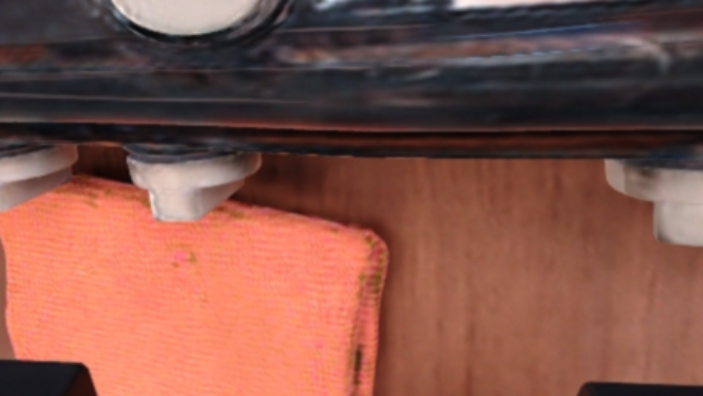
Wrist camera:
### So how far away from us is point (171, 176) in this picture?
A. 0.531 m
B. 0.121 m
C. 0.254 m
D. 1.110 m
B.

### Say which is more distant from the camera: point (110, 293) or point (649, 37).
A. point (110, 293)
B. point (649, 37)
A.

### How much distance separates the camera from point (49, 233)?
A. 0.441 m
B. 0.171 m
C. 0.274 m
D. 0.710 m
B.

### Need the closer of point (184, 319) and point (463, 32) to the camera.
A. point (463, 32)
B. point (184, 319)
A.

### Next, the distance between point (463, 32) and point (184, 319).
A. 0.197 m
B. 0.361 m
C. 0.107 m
C.

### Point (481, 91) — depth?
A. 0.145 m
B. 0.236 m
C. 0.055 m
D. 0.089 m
D.

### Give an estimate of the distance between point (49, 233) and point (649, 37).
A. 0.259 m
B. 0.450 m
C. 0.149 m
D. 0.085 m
C.

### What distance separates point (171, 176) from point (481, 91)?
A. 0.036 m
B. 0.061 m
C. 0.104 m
B.

